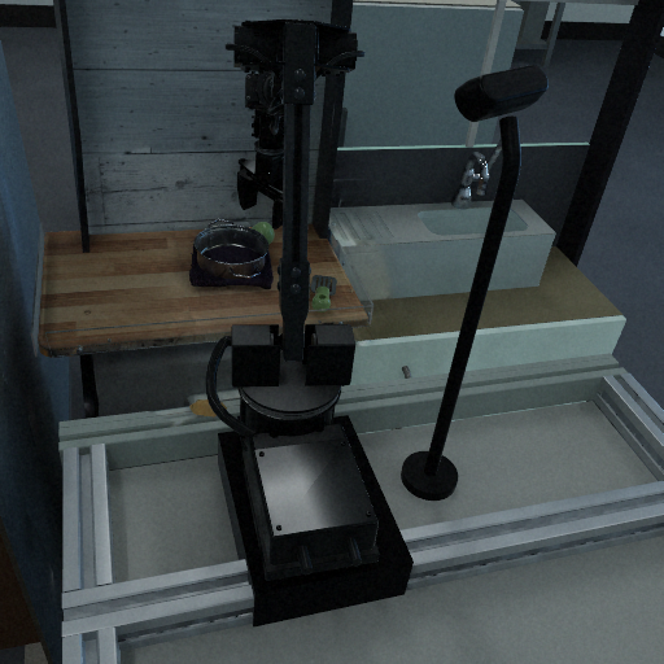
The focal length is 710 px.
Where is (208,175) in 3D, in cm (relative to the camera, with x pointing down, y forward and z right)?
(-21.6, 98.5, -17.1)

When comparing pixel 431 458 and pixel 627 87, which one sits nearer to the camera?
pixel 431 458

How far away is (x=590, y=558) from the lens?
0.703 m

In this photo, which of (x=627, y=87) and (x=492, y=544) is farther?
(x=627, y=87)

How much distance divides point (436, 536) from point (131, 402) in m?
0.438

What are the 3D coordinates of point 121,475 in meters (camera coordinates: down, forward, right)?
(0.146, 0.728, -0.215)

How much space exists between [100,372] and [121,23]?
0.413 meters

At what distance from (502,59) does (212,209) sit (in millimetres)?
912

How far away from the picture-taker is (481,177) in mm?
1046

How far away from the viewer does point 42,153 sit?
232.7 cm

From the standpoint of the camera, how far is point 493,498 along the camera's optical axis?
0.751 meters

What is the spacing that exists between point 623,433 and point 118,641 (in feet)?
1.953

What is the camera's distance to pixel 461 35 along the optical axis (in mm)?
1537

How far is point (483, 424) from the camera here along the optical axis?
0.839 m

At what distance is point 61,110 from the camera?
262.0cm

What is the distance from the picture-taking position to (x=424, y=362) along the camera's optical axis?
1.031 meters

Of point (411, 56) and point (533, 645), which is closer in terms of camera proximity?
point (533, 645)
